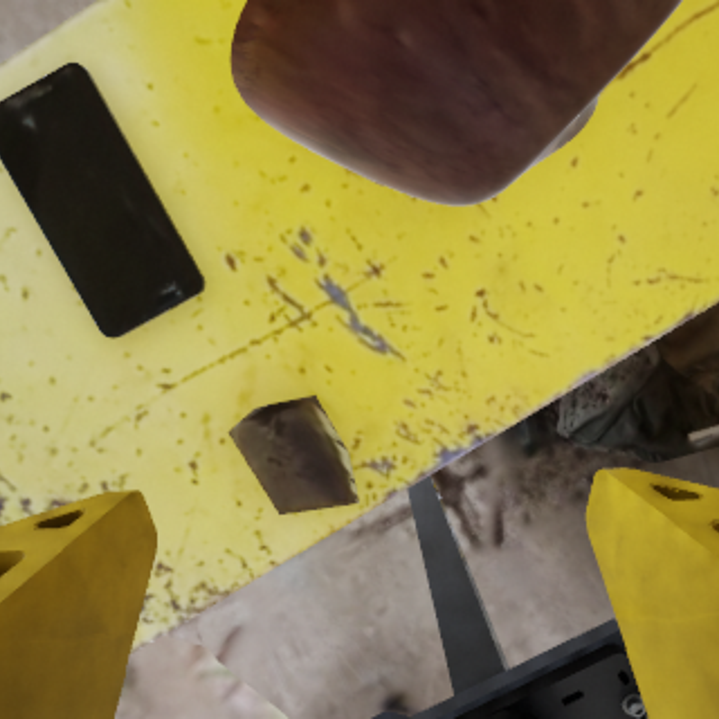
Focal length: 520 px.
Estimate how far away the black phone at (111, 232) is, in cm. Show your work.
True size ≈ 15.1 cm
Opposite edges: (27, 85), (159, 316)
Size in the image = sqrt((159 - 27)^2 + (316 - 85)^2) = 266 px
Depth = focal length * true size / size in the image = 520 * 15.1 / 266 = 29.5 cm
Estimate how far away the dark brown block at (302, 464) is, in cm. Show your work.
True size ≈ 7.2 cm
Opposite edges: (266, 404), (328, 507)
Size in the image = sqrt((328 - 266)^2 + (507 - 404)^2) = 120 px
Depth = focal length * true size / size in the image = 520 * 7.2 / 120 = 31.2 cm
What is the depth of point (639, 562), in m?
0.079
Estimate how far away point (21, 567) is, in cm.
6.6
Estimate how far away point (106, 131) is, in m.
0.306
